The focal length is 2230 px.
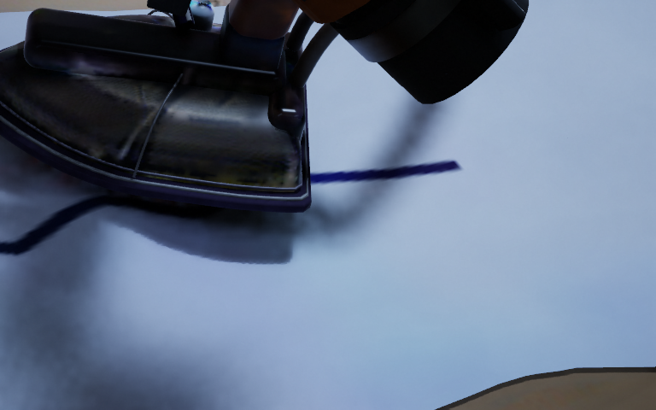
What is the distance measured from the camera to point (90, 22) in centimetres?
124.8

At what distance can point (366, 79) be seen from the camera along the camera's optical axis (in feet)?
4.591

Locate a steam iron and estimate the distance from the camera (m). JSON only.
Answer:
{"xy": [173, 137], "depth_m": 1.227}

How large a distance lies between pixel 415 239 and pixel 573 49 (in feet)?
0.797

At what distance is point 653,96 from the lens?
1.449m

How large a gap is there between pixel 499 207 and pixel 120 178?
24.2 centimetres

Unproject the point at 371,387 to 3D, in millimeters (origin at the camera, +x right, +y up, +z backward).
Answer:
(23, -98, -1193)

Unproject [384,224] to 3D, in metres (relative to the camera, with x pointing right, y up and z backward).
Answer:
(0.033, -0.011, -1.296)

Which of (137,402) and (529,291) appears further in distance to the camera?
(529,291)

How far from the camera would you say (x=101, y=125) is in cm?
122.6

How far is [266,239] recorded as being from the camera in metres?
1.265

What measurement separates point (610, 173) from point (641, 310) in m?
0.122

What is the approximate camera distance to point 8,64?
1248mm

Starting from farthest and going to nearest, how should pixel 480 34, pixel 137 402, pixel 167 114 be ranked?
pixel 167 114, pixel 137 402, pixel 480 34

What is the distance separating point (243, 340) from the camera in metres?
1.200

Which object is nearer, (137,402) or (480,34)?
(480,34)

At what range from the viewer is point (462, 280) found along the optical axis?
1.274 metres

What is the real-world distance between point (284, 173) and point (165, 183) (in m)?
0.067
